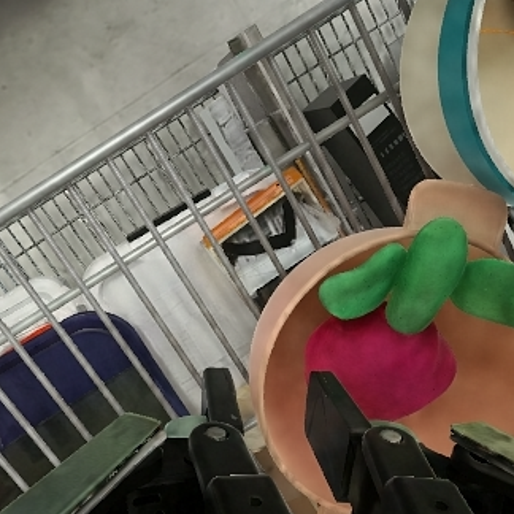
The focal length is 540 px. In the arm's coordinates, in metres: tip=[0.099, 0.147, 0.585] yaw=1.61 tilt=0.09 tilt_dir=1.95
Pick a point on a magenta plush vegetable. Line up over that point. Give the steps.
Magenta plush vegetable: at (362, 332)
Spot straight below the gripper: (163, 218)
Gap right in the picture ≈ 0.046 m
Gap up in the picture ≈ 0.010 m (measured parallel to the ground, though from here the point appears below the landing spot)
Picture right, in the arm's axes = (cos(yaw), sin(yaw)) = (cos(1.61), sin(1.61)) = (-0.039, 0.999)
Picture up, in the arm's axes = (-sin(yaw), cos(yaw)) = (-0.999, -0.039)
Move = gap right × picture right + gap up × picture up = 0.046 × (-0.039, 0.999) + 0.010 × (-0.999, -0.039) = (-0.012, 0.046) m
New position = tip + move = (0.099, 0.147) + (-0.012, 0.046) = (0.087, 0.193) m
Distance to move = √((-0.012)² + 0.046²) = 0.048 m
Lined up to begin with (within 0.02 m)? 0.048 ≥ 0.02, so no
